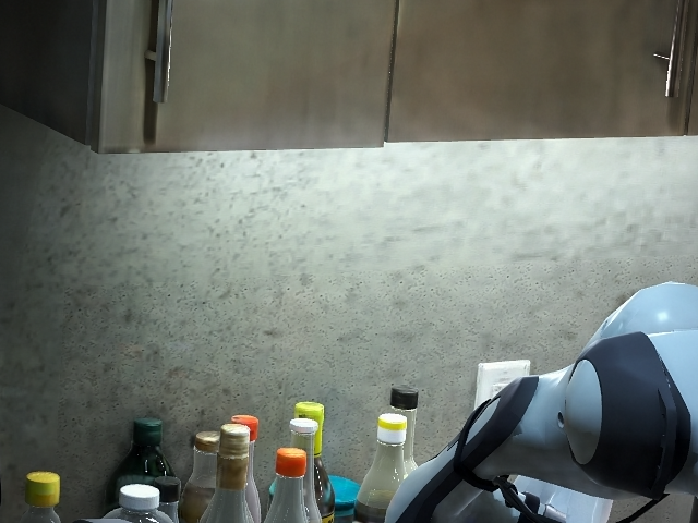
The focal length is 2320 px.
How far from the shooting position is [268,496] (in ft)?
8.201

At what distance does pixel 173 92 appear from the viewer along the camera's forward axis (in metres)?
2.109

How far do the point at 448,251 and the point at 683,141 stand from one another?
34.2cm

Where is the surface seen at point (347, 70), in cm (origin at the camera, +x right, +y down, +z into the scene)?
(-0.2, -18.1, 219.4)

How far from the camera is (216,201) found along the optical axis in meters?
2.482

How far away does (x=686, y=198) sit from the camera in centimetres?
280.0

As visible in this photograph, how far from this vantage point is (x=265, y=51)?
2.146m

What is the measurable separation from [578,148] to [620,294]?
0.199m

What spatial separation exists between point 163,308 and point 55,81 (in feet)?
1.311

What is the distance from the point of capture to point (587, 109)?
234.3 centimetres

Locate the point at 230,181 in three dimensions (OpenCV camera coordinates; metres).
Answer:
(-0.127, -0.086, 2.485)

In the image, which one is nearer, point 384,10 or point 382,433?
point 384,10

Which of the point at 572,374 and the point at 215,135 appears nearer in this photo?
the point at 572,374

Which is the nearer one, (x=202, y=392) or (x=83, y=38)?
(x=83, y=38)

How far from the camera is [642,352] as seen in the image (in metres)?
1.475

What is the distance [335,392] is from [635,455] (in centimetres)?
117.7

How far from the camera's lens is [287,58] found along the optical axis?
2.159 m
